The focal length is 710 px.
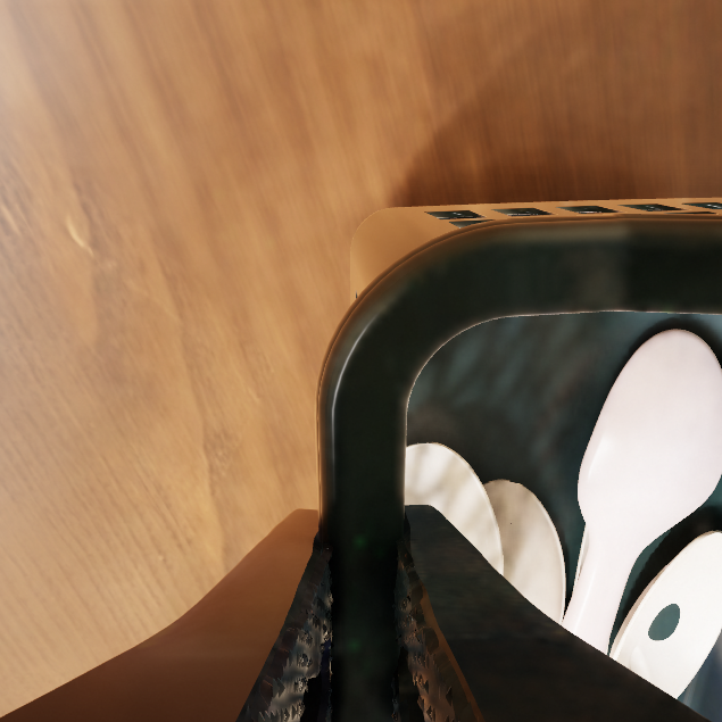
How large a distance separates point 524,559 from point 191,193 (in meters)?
0.113

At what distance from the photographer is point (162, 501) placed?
179mm

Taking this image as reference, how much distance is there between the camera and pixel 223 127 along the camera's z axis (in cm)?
14.0

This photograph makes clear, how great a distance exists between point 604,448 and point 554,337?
2.7cm

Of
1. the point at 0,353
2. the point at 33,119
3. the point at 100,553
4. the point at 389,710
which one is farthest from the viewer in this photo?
the point at 100,553

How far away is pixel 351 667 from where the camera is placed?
0.072 meters

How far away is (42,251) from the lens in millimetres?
146

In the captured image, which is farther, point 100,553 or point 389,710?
point 100,553

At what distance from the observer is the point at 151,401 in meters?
0.166

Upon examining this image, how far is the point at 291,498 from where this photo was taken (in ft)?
0.608

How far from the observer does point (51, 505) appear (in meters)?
0.174

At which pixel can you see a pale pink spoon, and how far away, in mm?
(665, 475), 153 mm

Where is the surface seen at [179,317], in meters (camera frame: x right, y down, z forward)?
(-0.041, -0.010, 0.157)

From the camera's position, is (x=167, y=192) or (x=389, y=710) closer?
(x=389, y=710)

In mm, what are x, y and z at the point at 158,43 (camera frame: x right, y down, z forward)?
(-38, -59, 132)

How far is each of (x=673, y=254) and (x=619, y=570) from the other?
135 millimetres

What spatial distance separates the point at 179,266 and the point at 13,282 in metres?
0.034

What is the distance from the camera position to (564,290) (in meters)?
0.057
